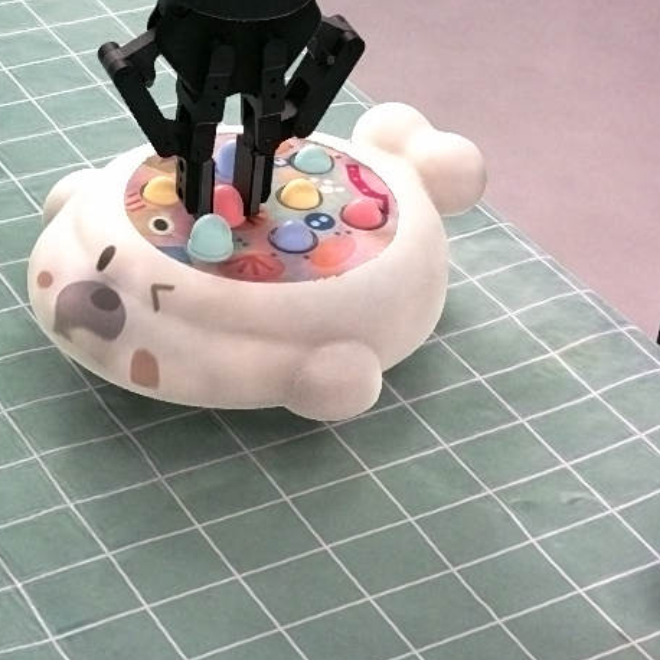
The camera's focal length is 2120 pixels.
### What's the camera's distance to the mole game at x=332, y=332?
About 1025 mm.

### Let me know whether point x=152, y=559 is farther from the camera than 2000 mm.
no

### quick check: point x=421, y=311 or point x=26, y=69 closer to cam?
The nearer one is point x=421, y=311.

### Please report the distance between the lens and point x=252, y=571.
Point x=252, y=571 sits about 981 mm away.

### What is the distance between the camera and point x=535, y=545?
Depth: 1015 mm.

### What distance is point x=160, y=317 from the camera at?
Approximately 1022 mm.

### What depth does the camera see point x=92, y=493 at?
1013 mm from the camera.

